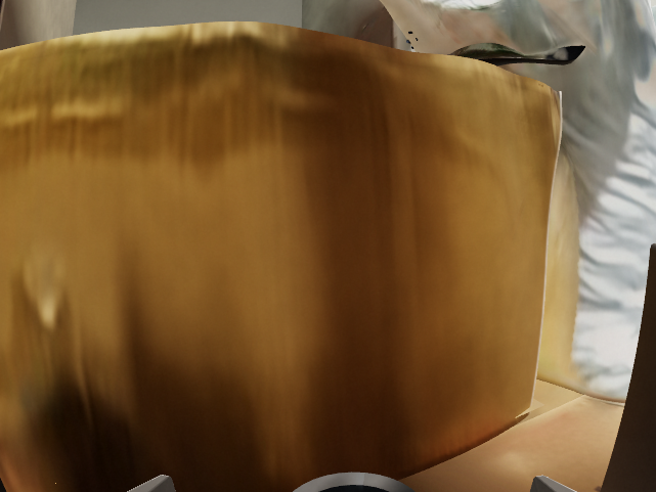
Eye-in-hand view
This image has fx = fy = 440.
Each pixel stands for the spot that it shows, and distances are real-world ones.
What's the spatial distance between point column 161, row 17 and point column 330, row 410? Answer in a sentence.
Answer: The distance of point column 161, row 17 from point column 330, row 410 is about 52.5in.
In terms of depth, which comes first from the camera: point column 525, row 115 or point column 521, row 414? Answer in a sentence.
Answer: Comparing point column 525, row 115 and point column 521, row 414, the smaller distance from the camera belongs to point column 525, row 115.
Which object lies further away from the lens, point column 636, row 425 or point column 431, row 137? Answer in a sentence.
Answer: Between point column 636, row 425 and point column 431, row 137, the object deeper in the scene is point column 431, row 137.
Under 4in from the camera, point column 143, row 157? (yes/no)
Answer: No
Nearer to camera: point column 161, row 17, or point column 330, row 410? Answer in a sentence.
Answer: When point column 161, row 17 and point column 330, row 410 are compared by distance to the camera, the closer is point column 330, row 410.
